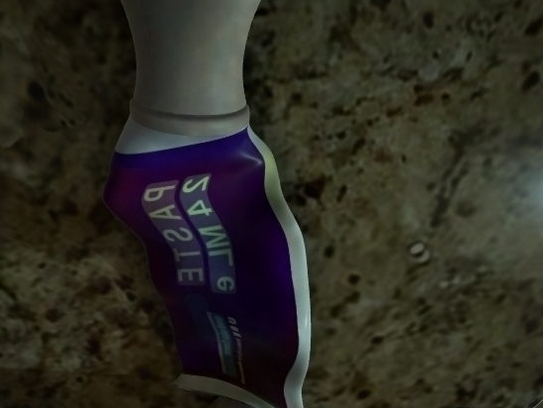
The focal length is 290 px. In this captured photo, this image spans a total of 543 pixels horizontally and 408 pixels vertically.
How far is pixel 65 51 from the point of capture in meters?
0.082

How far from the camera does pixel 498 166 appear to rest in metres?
0.105

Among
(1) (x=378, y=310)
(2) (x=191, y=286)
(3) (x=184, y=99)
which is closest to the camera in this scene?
(3) (x=184, y=99)

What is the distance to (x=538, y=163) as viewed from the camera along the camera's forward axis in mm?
106

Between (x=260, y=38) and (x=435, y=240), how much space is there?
0.094 meters

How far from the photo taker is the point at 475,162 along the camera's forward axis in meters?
0.104

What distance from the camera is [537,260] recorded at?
0.118 m

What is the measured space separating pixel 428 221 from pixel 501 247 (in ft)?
0.107

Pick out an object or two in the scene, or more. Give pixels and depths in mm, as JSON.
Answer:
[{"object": "toothpaste tube", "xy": [233, 244], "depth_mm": 87}]

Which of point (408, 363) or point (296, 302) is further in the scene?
point (408, 363)

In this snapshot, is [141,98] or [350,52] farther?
[350,52]

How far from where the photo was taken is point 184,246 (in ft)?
0.271

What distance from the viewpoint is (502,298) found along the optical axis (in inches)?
4.82

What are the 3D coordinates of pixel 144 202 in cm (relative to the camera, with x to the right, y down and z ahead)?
(-3.4, 0.0, 7.5)

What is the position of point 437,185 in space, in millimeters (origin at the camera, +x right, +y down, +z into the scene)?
(58, -6, 105)

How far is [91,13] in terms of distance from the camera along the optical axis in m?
0.080

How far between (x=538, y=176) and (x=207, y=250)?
0.387ft

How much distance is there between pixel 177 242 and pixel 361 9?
8.6 centimetres
